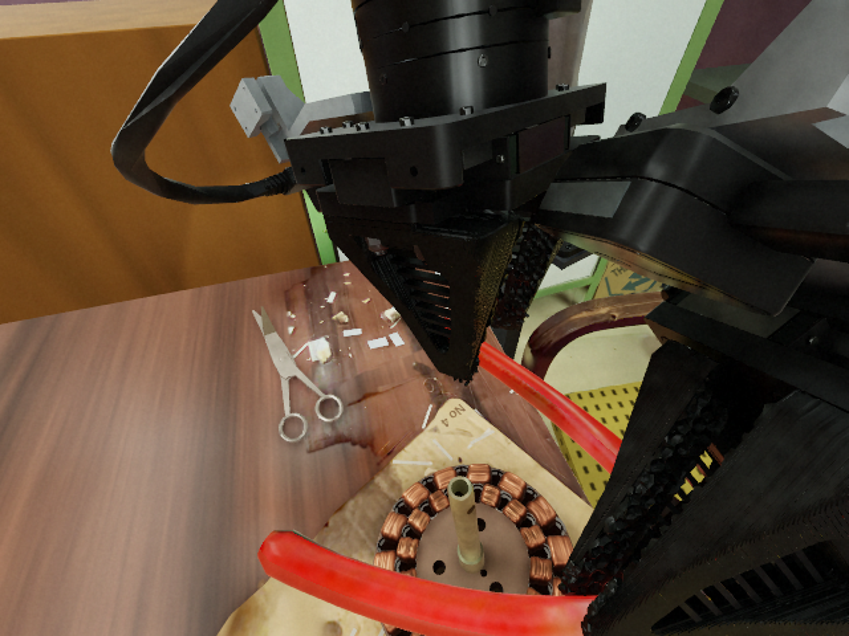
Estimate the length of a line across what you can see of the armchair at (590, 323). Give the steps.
True span ≈ 23.5 cm
Opposite edges: (521, 361), (651, 291)
Span in pixels = sqrt((651 - 521)^2 + (361 - 291)^2) = 148 px
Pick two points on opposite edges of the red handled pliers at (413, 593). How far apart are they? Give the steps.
True span ≈ 8.7 cm
Opposite edges: (260, 560), (582, 631)
Span in pixels = sqrt((582 - 260)^2 + (631 - 560)^2) = 330 px
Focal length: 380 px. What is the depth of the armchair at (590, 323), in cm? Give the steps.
Distance = focal length * true span / span in pixels = 380 * 23.5 / 148 = 60.3 cm
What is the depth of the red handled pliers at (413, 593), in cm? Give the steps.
Distance = focal length * true span / span in pixels = 380 * 8.7 / 330 = 10.0 cm
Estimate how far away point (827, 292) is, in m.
0.096
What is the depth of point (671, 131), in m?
0.063
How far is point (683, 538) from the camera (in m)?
0.087
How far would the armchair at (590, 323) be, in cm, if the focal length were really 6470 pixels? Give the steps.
Distance = focal length * true span / span in pixels = 6470 * 23.5 / 148 = 1027.3 cm
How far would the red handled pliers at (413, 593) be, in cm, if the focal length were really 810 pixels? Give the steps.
Distance = focal length * true span / span in pixels = 810 * 8.7 / 330 = 21.4 cm
